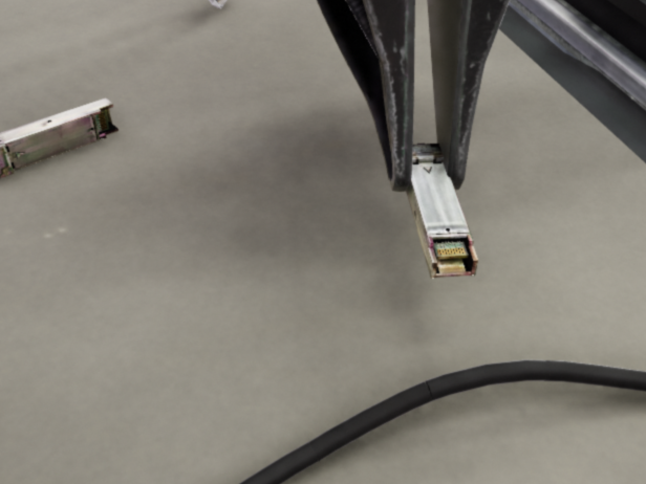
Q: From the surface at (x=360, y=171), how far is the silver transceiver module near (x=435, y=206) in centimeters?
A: 8.9
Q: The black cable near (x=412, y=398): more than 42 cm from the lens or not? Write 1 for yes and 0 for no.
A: 0
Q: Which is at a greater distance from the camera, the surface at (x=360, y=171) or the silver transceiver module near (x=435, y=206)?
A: surface at (x=360, y=171)
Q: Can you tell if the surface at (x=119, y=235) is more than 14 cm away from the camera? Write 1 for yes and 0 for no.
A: 1
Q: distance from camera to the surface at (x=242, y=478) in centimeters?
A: 21.4
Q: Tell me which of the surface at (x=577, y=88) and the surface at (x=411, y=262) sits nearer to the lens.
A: surface at (x=411, y=262)
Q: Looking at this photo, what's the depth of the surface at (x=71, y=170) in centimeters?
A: 32.6
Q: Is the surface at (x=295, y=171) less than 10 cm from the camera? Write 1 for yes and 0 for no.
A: 0
